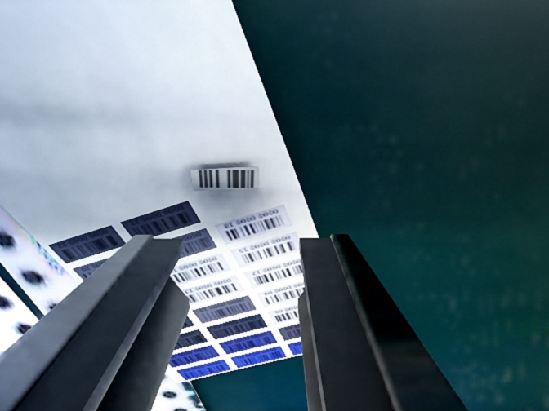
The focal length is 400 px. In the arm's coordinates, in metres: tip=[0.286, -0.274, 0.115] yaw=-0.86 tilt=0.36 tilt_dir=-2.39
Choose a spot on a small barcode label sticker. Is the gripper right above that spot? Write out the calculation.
Small barcode label sticker: pixel (203, 180)
Going straight down, the gripper lands at: (246, 210)
Error right in the image: about -0.010 m
Error up in the image: about 0.013 m
Image right, in the arm's axes = (cos(yaw), sin(yaw)) = (cos(-0.86), sin(-0.86)) = (0.652, -0.758)
Image up, in the arm's axes = (-sin(yaw), cos(yaw)) = (0.758, 0.652)
Move = error right * image right + error up * image up = -0.010 * (0.652, -0.758) + 0.013 * (0.758, 0.652) = (0.003, 0.016) m
New position = tip + move = (0.286, -0.274) + (0.003, 0.016) = (0.289, -0.258) m
Length of the move = sqrt(0.003^2 + 0.016^2) = 0.016 m
Lined up (within 0.02 m)? 0.016 < 0.02, so yes
